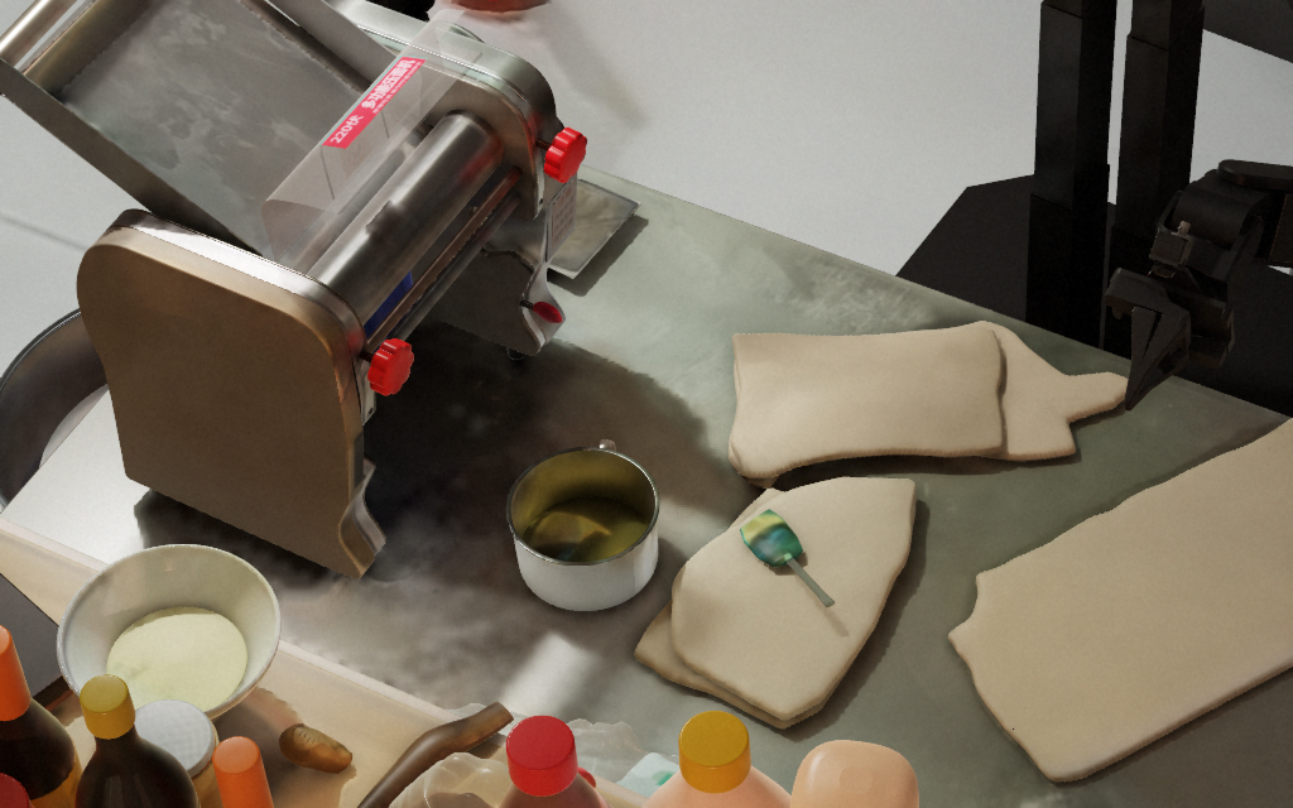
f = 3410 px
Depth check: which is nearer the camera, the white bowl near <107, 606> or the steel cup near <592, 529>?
white bowl
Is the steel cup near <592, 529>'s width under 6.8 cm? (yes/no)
no
